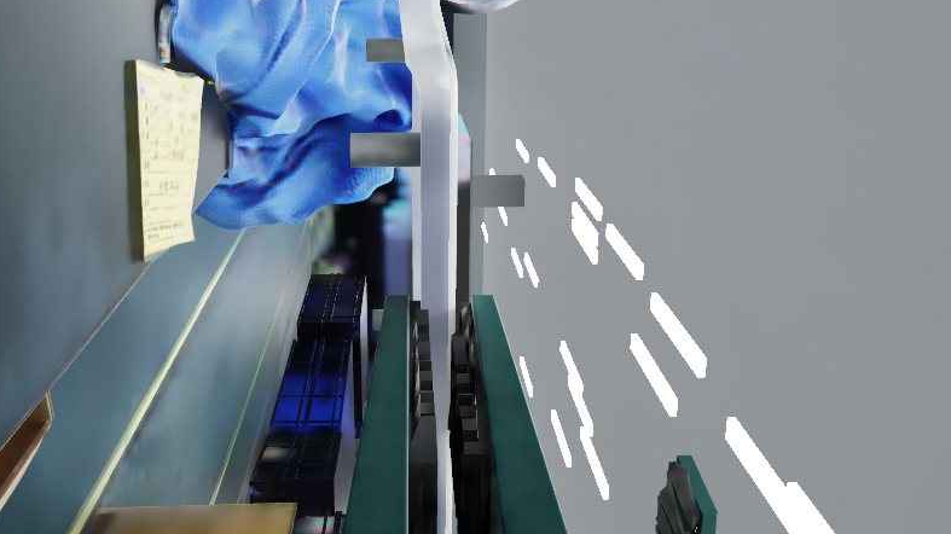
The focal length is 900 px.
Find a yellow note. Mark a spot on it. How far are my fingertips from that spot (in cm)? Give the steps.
Where the fingertips would meet: pixel (439, 356), depth ≈ 16.3 cm
Yellow note: pixel (157, 134), depth ≈ 50.2 cm
Ahead = object depth - fingertip depth = 50.2 - 16.3 = 33.9 cm
Right of the fingertips ≈ -14.7 cm
Down from the fingertips ≈ -7.5 cm
Total distance = √(ahead² + right² + down²) = √(33.9² + (-14.7)² + (-7.5)²) = 37.7 cm
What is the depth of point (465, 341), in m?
0.14
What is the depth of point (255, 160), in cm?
79.5
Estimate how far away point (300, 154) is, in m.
0.84
